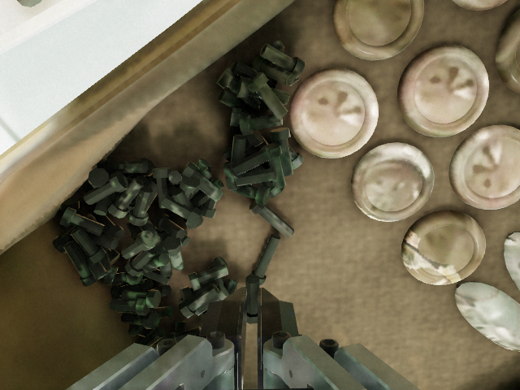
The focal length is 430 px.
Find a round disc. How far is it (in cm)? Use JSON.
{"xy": [387, 171], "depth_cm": 21.8}
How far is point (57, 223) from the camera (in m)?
0.233
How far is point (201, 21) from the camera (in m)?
0.082
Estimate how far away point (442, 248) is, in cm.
23.1
